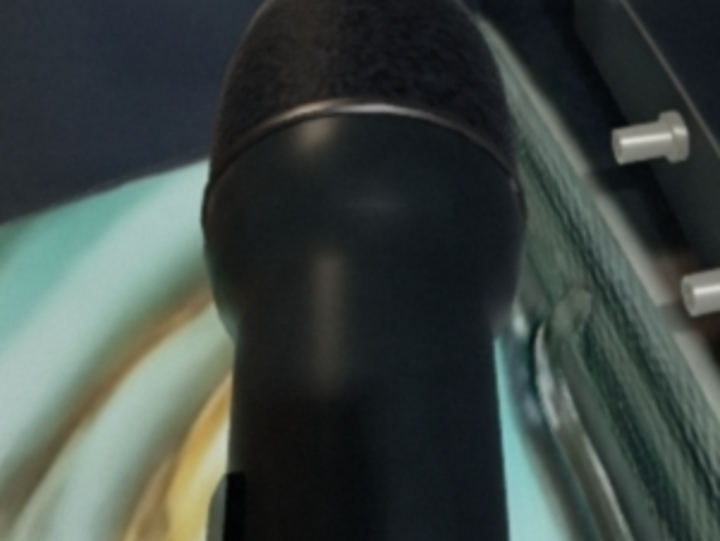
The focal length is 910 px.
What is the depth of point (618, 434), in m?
0.32
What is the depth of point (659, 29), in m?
0.24
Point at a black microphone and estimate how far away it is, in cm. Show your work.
Position in the image: (336, 338)
Edges: (208, 520), (509, 517)
Size in pixels = √((509 − 208)² + (520 − 517)²) = 301 px
Actual size ≈ 3.4 cm
Depth = focal length × actual size ÷ size in pixels = 910 × 3.4 ÷ 301 = 10.3 cm
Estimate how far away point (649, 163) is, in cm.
26.9
